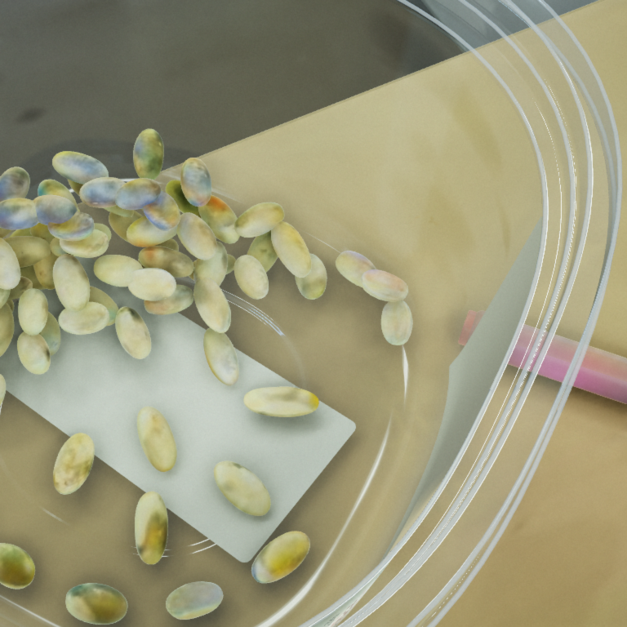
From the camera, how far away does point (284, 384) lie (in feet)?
0.97

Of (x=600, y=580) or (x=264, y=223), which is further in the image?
(x=264, y=223)

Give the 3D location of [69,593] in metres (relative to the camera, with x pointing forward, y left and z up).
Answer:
(0.265, 0.059, -0.068)

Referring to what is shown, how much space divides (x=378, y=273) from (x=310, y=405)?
0.04m

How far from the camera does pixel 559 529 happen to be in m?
0.28

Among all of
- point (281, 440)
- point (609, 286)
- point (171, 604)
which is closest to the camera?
point (171, 604)

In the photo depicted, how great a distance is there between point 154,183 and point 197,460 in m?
0.08

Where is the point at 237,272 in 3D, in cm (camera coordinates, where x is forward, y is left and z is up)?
(30.1, 2.1, 1.1)

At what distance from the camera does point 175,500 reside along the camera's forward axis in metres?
0.28

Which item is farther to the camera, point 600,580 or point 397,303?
point 397,303

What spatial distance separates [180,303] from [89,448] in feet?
0.16

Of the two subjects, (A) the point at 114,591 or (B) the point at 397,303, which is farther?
(B) the point at 397,303

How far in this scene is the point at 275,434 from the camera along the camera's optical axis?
28.9cm

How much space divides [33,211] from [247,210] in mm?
59

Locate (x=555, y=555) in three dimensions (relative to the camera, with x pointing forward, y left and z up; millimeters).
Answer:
(280, -62, -62)

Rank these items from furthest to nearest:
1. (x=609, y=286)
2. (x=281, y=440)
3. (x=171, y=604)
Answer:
(x=609, y=286) > (x=281, y=440) > (x=171, y=604)

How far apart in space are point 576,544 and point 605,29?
0.18 m

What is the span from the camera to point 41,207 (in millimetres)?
293

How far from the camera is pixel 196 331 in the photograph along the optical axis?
30.3cm

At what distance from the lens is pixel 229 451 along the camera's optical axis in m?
0.29

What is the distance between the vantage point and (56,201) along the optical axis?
0.29 meters

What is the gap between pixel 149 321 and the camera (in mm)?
304

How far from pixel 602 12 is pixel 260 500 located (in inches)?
8.19
